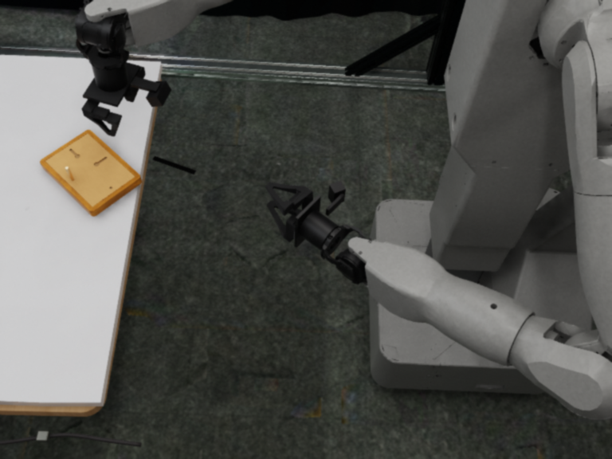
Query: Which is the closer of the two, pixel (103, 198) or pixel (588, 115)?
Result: Should be pixel (588, 115).
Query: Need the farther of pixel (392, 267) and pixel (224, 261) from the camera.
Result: That's pixel (224, 261).
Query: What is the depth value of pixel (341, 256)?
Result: Around 1.184 meters.
